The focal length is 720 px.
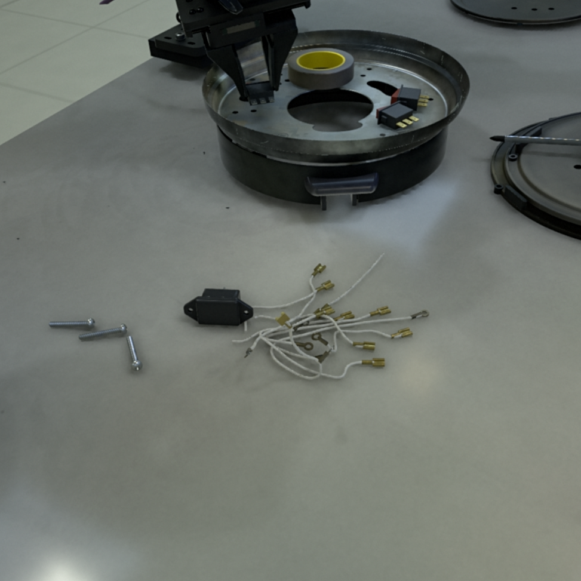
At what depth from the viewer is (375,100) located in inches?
26.46

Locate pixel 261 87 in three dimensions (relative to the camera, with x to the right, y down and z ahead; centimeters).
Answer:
(-2.6, -18.3, 64.3)

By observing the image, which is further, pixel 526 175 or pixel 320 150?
pixel 526 175

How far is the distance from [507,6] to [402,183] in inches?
19.17

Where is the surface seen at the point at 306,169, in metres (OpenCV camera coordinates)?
(0.013, -0.100, 0.589)

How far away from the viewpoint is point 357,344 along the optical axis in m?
0.485

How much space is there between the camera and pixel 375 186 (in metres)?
0.584

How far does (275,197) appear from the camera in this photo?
0.620 meters

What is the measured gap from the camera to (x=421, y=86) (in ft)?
2.272

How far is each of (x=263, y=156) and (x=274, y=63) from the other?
7.9 centimetres

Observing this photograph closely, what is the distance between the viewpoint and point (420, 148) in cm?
60.4

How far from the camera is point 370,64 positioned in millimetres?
739

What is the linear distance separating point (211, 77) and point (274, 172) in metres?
0.142

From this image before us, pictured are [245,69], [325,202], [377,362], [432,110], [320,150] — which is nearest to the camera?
[377,362]

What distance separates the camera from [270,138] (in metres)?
0.572

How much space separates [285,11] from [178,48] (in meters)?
0.267

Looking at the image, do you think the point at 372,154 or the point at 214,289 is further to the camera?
the point at 372,154
